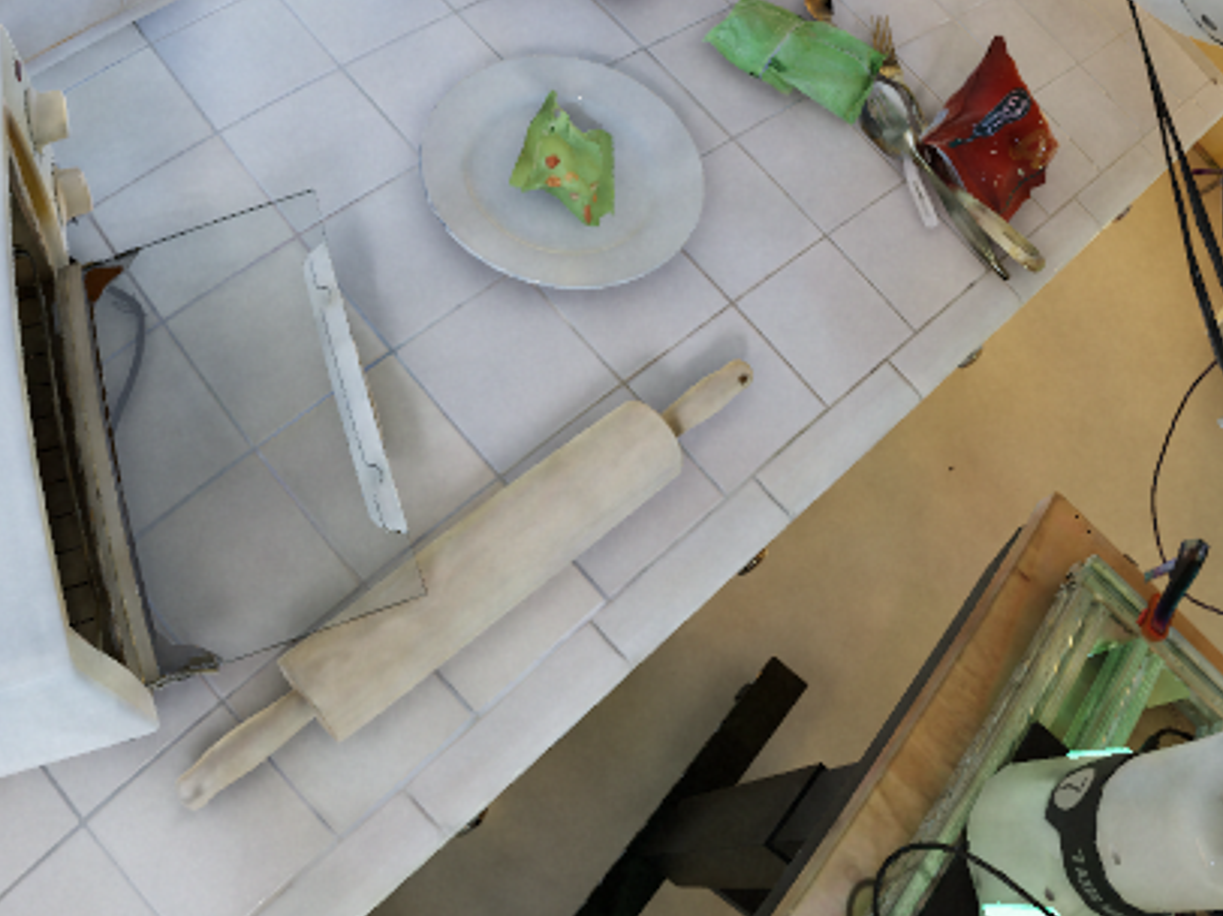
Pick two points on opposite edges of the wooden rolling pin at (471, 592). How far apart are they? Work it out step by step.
Physical size ≈ 5.6 cm
Opposite edges: (434, 542), (493, 621)
Size in pixels = √((493 - 434)² + (621 - 542)²) = 99 px
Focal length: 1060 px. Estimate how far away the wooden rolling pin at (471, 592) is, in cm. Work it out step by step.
Distance = focal length · physical size / size in pixels = 1060 · 5.6 / 99 = 60.0 cm
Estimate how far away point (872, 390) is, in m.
0.784
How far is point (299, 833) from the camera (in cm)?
54.1
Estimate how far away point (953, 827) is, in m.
0.758
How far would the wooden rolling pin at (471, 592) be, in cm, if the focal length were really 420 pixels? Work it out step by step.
Distance = focal length · physical size / size in pixels = 420 · 5.6 / 99 = 23.8 cm
